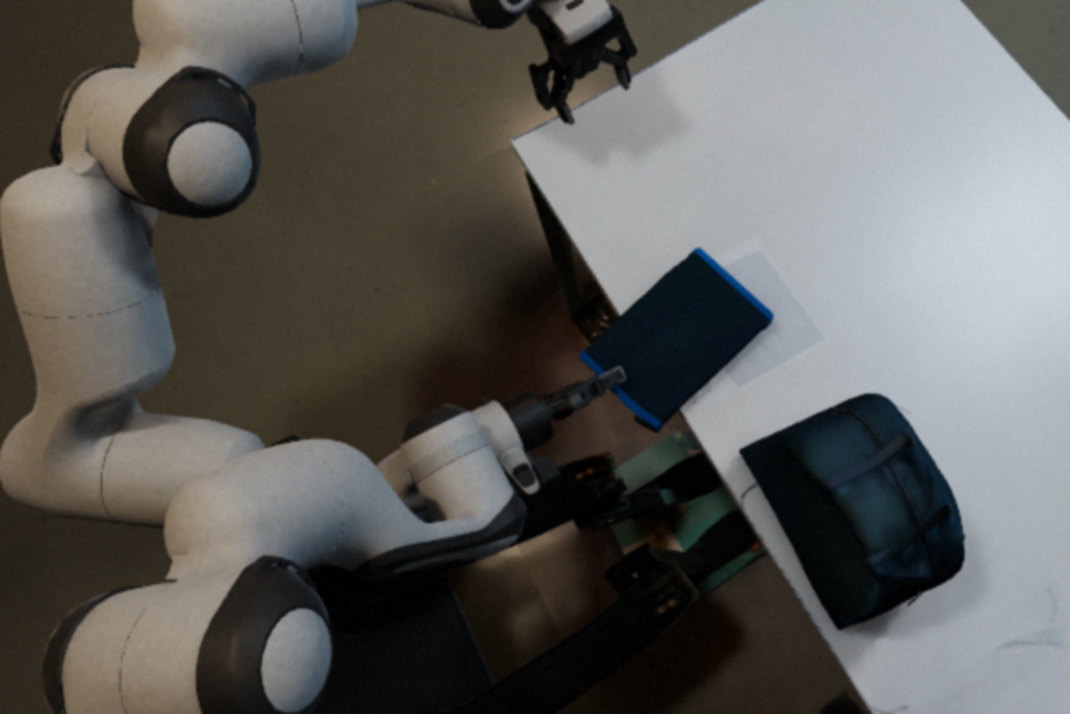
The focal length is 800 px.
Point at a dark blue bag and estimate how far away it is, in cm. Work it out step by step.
Pixel: (886, 506)
Endpoints: (815, 414), (915, 601)
Apparent size = √((915 - 815)² + (601 - 414)²) = 212 px
True size ≈ 23.5 cm
Distance from the camera = focal length · true size / apparent size = 800 · 23.5 / 212 = 88.7 cm
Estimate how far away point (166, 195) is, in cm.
62.9
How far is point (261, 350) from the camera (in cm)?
199.9
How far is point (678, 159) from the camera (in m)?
1.281
